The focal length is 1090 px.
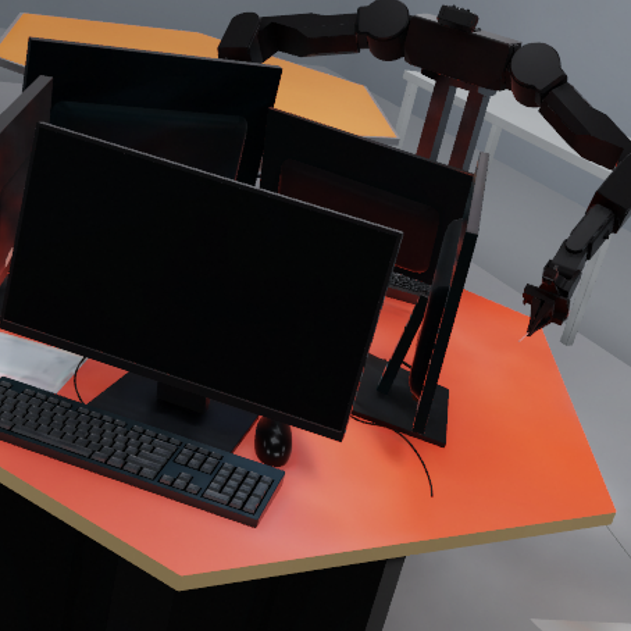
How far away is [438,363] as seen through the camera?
5.386 ft

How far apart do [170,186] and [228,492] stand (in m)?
0.453

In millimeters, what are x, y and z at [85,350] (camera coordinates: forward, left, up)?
(1681, 354, -55)

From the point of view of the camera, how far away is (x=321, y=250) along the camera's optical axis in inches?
61.80

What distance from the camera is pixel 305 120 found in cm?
232.9

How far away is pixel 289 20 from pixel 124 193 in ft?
4.463

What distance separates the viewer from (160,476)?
1.560 m

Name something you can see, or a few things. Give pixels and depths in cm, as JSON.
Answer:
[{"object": "monitor", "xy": [400, 410], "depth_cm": 193.4}]

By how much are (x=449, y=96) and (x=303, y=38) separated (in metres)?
0.410

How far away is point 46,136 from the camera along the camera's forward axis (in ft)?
5.357

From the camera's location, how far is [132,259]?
163.7cm

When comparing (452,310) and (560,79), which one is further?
(560,79)

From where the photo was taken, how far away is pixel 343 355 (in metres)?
1.590

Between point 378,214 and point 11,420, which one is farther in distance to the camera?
point 378,214

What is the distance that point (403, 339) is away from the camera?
1955 mm

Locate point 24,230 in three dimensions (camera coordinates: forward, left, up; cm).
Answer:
(166.8, 44.2, 12.9)

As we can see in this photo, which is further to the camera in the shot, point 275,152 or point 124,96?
point 275,152

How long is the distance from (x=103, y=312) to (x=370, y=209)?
830mm
